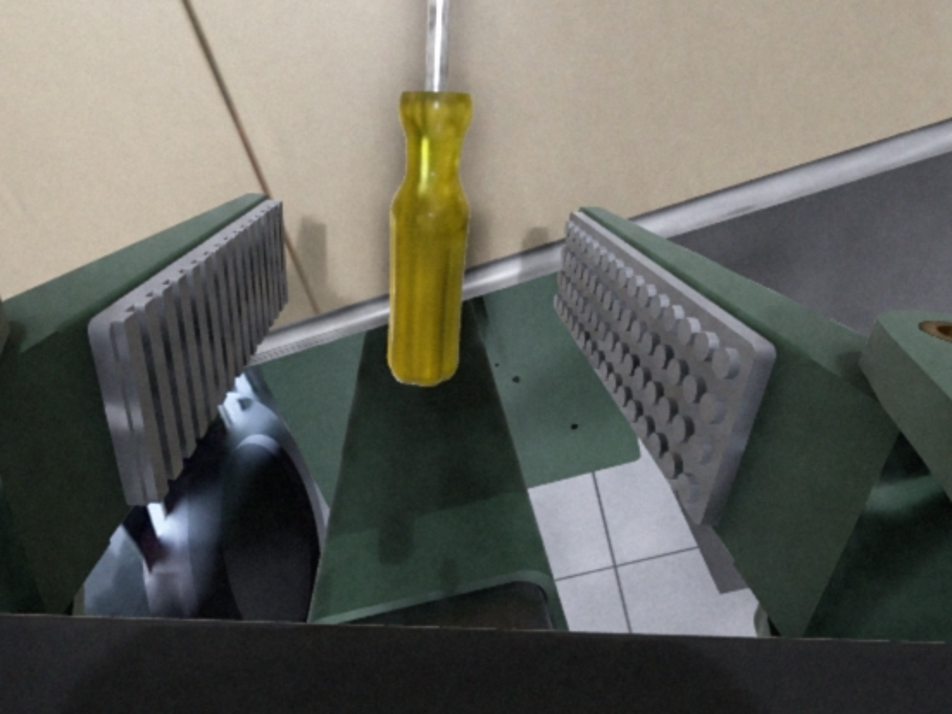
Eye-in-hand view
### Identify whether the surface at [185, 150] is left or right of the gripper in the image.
left

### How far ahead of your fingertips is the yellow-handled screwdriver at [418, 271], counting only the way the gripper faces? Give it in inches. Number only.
1.2

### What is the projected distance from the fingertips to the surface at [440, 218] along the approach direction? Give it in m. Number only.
0.030

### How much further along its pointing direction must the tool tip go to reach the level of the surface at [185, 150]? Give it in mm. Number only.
52

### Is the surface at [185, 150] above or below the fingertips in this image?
above

